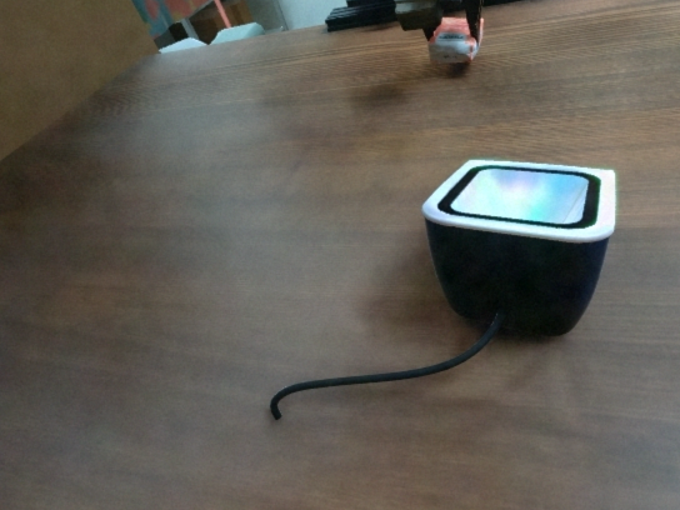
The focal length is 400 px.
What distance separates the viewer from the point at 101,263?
0.409m

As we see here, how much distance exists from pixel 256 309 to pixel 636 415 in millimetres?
245

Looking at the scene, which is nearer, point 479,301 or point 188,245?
point 479,301

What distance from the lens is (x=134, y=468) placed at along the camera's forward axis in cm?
24.8

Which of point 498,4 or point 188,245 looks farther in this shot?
point 498,4

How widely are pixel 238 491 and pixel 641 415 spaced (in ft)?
0.687

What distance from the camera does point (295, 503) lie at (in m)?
0.203

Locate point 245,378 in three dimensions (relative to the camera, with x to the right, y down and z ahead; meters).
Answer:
(-0.054, 0.080, 0.266)

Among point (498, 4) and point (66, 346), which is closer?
point (66, 346)

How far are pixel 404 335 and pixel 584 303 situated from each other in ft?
0.354

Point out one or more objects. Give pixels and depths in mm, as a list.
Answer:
- barcode scanner (511, 210): 230 mm

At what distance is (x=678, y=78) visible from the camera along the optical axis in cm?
34.2

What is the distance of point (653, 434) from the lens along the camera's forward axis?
0.540 feet

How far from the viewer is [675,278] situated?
21.1 cm

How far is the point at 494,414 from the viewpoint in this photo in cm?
19.6

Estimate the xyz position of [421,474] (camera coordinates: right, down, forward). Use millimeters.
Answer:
(44, 110, 190)

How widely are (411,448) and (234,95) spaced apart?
0.565 m

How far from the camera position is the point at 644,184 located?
0.267 meters
